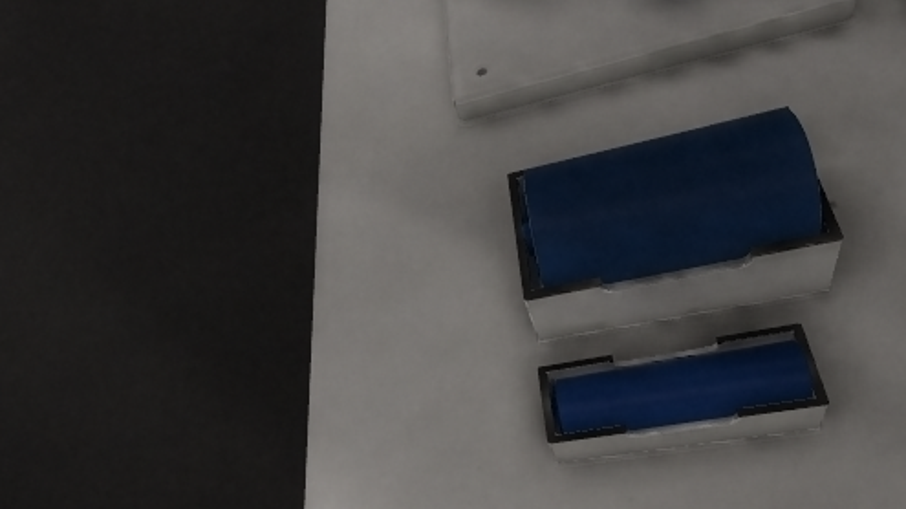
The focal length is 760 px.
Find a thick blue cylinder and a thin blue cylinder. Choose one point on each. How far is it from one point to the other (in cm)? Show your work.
Thick blue cylinder: pixel (665, 222), depth ~ 16.1 cm
Thin blue cylinder: pixel (588, 407), depth ~ 16.1 cm
Offset across the image ~ 4.3 cm
Depth offset = 16.1 - 16.1 = 0.0 cm
Total distance = sqrt(offset across the image**2 + depth offset**2) = sqrt(4.3**2 + 0.0**2) = 4.3 cm
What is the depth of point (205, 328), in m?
0.239
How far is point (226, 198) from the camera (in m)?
0.267
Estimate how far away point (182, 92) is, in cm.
30.8
